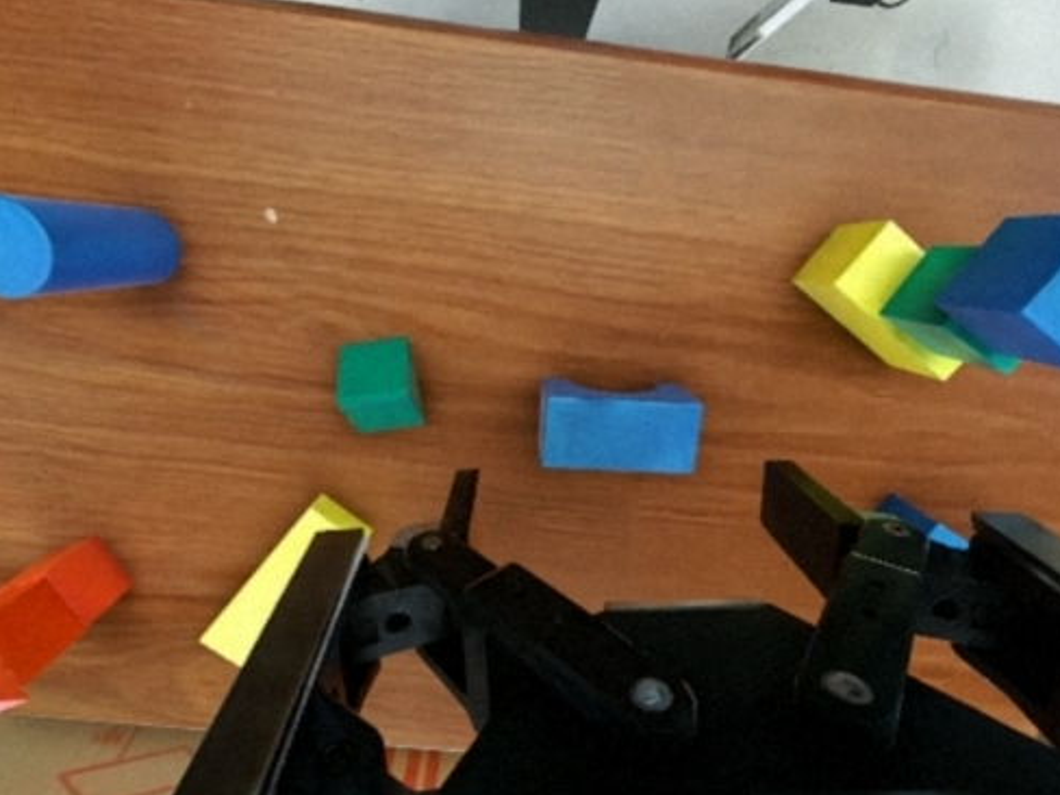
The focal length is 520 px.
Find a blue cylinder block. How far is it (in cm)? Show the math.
Pixel: (24, 246)
Opposite edges: (62, 200), (62, 292)
Apparent size = 292 - 200 = 92 px
True size ≈ 2.9 cm
Depth = focal length * true size / apparent size = 520 * 2.9 / 92 = 16.4 cm
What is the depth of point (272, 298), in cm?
21.5
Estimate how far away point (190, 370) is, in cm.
22.3
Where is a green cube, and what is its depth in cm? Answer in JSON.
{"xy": [961, 344], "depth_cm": 16.4}
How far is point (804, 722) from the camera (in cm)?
6.9
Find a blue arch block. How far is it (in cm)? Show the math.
Pixel: (672, 433)
Opposite edges: (538, 422), (699, 429)
Apparent size = sqrt((699 - 538)^2 + (429 - 422)^2) = 161 px
True size ≈ 6.2 cm
Depth = focal length * true size / apparent size = 520 * 6.2 / 161 = 20.0 cm
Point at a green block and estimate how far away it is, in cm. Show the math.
Pixel: (376, 368)
Opposite edges: (370, 341), (383, 429)
Apparent size = sqrt((383 - 370)^2 + (429 - 341)^2) = 89 px
True size ≈ 3.9 cm
Depth = focal length * true size / apparent size = 520 * 3.9 / 89 = 22.8 cm
